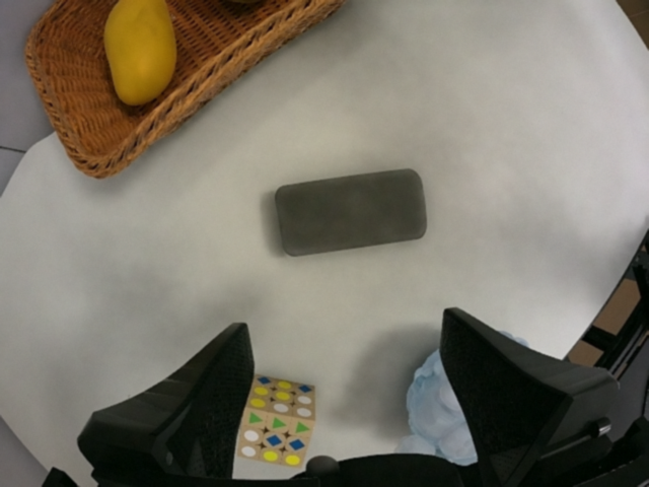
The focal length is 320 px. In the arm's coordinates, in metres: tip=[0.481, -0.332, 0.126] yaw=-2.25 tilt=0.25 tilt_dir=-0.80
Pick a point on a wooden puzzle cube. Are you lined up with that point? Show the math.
Wooden puzzle cube: at (264, 425)
Going straight down, the gripper lands at: (326, 273)
Gap right in the picture ≈ -0.058 m
Gap up in the picture ≈ -0.108 m
Picture right, in the arm's axes = (cos(yaw), sin(yaw)) = (cos(-2.25), sin(-2.25)) = (-0.628, -0.778)
Picture up, in the arm's axes = (-sin(yaw), cos(yaw)) = (0.778, -0.628)
Move = gap right * picture right + gap up * picture up = -0.058 * (-0.628, -0.778) + (-0.108) * (0.778, -0.628) = (-0.048, 0.113) m
Goal = tip + move = (0.481, -0.332) + (-0.048, 0.113) = (0.433, -0.219) m
Distance to move = sqrt((-0.048)^2 + 0.113^2) = 0.123 m
Lined up (within 0.02 m)? 0.123 >= 0.02, so no
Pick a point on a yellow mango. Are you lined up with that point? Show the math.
Yellow mango: at (133, 32)
Going straight down, the gripper lands at: (326, 273)
Gap right in the picture ≈ -0.136 m
Gap up in the picture ≈ 0.196 m
Picture right, in the arm's axes = (cos(yaw), sin(yaw)) = (cos(-2.25), sin(-2.25)) = (-0.628, -0.778)
Picture up, in the arm's axes = (-sin(yaw), cos(yaw)) = (0.778, -0.628)
Move = gap right * picture right + gap up * picture up = -0.136 * (-0.628, -0.778) + 0.196 * (0.778, -0.628) = (0.238, -0.017) m
Goal = tip + move = (0.481, -0.332) + (0.238, -0.017) = (0.719, -0.349) m
Distance to move = sqrt(0.238^2 + (-0.017)^2) = 0.239 m
Lined up (within 0.02 m)? 0.239 >= 0.02, so no
